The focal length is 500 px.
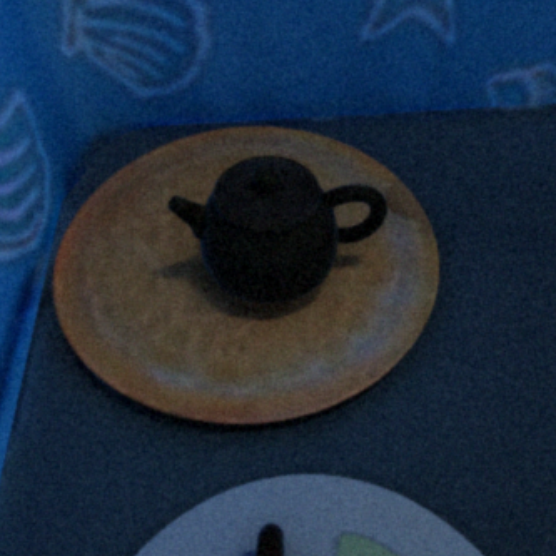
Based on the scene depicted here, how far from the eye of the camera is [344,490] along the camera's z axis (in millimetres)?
220

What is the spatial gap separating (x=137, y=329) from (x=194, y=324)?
3.0 cm

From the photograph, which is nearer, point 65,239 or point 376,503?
point 376,503

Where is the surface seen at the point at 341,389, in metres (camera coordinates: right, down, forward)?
(0.031, 0.055, 0.242)

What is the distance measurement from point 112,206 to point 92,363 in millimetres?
116

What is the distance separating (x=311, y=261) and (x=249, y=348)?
0.057 meters

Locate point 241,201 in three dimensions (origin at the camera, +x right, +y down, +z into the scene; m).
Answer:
(-0.018, -0.037, 0.245)

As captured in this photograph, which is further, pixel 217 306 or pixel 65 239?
pixel 65 239

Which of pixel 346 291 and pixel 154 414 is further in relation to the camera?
pixel 346 291

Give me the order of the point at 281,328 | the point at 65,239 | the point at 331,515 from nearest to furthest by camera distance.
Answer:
1. the point at 331,515
2. the point at 281,328
3. the point at 65,239

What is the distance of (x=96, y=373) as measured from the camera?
0.251m

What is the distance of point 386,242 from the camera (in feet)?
1.011

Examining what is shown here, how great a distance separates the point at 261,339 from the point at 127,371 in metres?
0.069

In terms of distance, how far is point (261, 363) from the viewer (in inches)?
10.26

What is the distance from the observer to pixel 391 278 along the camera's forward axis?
11.49 inches

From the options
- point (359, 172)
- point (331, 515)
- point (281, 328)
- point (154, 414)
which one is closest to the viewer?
point (331, 515)

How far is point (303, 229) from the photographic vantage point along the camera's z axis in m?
0.245

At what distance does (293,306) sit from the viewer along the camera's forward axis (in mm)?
282

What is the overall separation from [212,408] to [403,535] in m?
0.100

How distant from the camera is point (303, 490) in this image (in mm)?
221

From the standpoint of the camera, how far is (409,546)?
0.206 metres

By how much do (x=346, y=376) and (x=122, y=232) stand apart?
0.550ft

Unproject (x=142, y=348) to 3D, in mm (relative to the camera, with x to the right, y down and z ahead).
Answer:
(-72, 37, 268)
